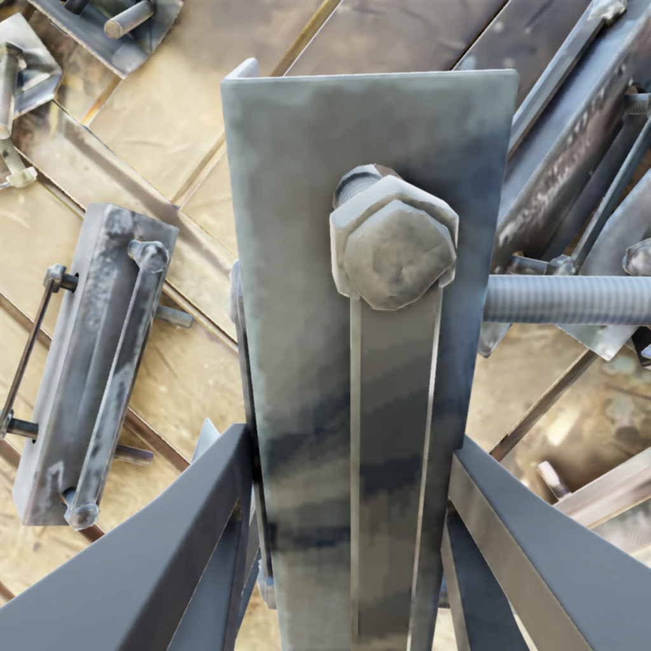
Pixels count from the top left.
Q: What is the distance between the surface at 135,100 and the grey bracket near 331,432, measured point to point?
A. 0.92 m
B. 0.25 m
C. 1.75 m
D. 0.48 m
A: B
Q: Depth estimate for the surface at 277,276, please.
A. 0.08 m
B. 0.17 m
C. 0.37 m
A: A
Q: Tell me which of the grey bracket near 331,432 and the surface at 559,126 is more distant from the lens.
A. the grey bracket near 331,432
B. the surface at 559,126
A: B
Q: camera distance: the surface at 331,456 less than the surface at 568,224?
A. No
B. Yes
A: B
Q: is the surface at 150,351 further away than 0.12 m from cam
A. Yes
B. No
A: A
Q: Roughly how much farther back than the surface at 238,472 is the surface at 135,100?
A. 0.33 m
B. 0.19 m
C. 1.00 m
D. 0.58 m
A: B
